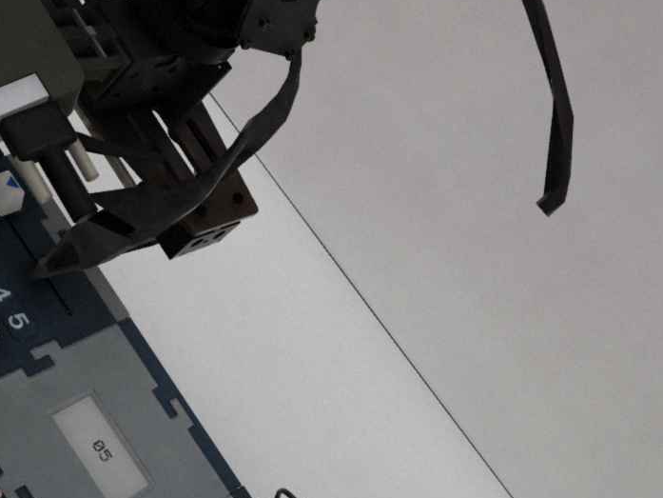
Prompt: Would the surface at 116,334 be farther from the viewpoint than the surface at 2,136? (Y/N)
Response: Y.

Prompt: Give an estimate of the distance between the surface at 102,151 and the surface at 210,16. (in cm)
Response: 7.3

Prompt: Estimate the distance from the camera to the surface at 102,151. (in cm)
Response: 40.0

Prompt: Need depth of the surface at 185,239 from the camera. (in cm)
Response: 45.7

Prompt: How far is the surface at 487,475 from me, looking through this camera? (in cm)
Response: 83.0

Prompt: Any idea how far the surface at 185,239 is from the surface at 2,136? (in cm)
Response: 9.9

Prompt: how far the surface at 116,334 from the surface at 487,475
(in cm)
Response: 37.9

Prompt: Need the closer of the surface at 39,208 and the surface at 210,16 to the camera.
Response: surface at 210,16

